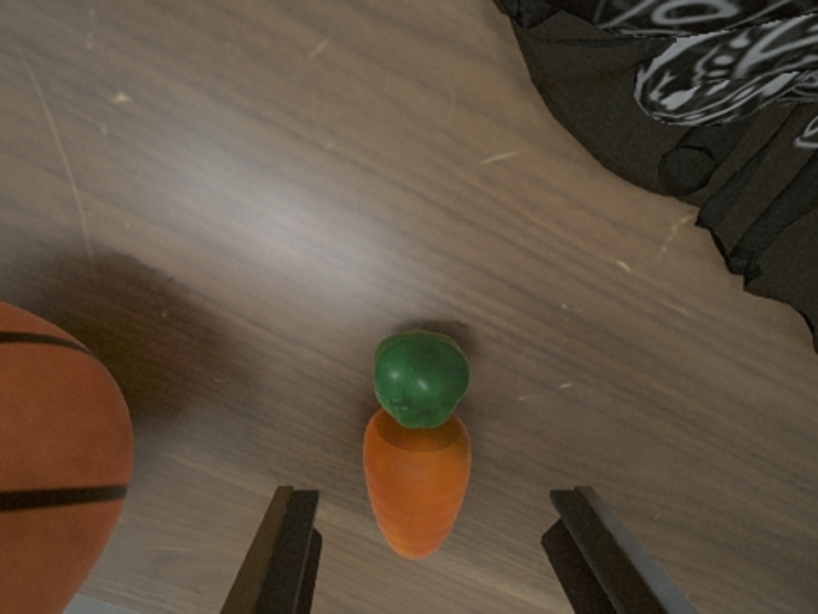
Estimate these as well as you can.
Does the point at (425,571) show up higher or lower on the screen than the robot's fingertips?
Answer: The point at (425,571) is lower in the picture.
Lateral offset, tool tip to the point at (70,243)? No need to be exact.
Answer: 13cm to the left.
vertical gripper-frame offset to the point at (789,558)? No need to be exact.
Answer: Just 9cm down.
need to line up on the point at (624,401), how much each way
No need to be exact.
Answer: It needs 9cm to the right and 1cm up.
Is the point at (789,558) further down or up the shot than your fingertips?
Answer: In the shot, the point at (789,558) appears further down.
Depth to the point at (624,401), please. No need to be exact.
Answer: Roughly 14cm from the viewpoint.
